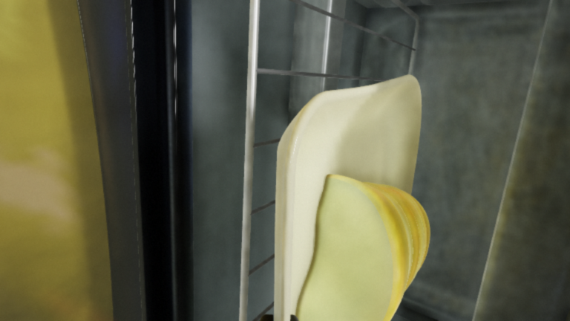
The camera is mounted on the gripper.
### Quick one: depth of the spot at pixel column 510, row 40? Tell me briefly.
Estimated at 241 mm.

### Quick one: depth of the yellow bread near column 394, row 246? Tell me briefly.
Estimated at 98 mm.

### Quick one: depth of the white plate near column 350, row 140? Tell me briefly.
Estimated at 124 mm.

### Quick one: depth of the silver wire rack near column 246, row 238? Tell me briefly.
Estimated at 122 mm.

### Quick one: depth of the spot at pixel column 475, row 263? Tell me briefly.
Estimated at 281 mm.

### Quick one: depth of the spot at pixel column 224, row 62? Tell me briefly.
Estimated at 157 mm.

